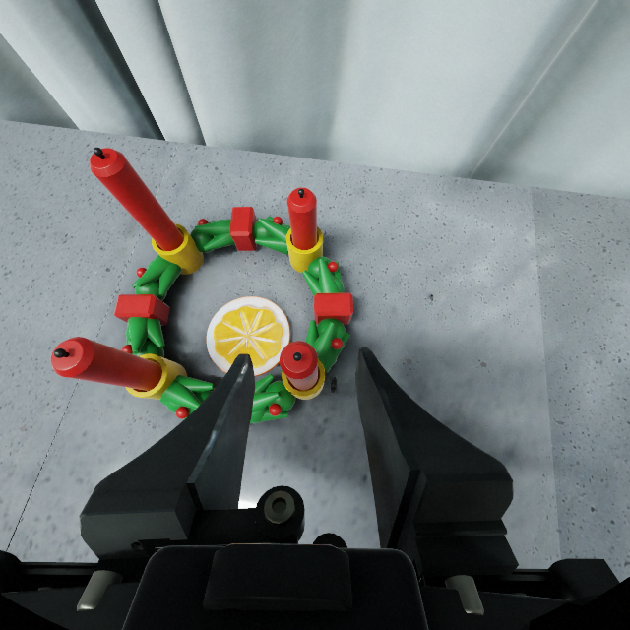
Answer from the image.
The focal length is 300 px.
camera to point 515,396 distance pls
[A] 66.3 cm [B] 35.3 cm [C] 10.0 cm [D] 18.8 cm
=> D
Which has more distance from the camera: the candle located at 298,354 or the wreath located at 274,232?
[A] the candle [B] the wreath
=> B
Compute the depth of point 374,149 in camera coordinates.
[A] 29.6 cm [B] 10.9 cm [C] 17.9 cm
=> A
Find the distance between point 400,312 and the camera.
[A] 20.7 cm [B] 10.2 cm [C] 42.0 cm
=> A
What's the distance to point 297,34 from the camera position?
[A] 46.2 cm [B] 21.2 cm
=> B
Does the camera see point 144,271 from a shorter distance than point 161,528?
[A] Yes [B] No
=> B
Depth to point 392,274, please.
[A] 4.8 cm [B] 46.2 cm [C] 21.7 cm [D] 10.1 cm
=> C
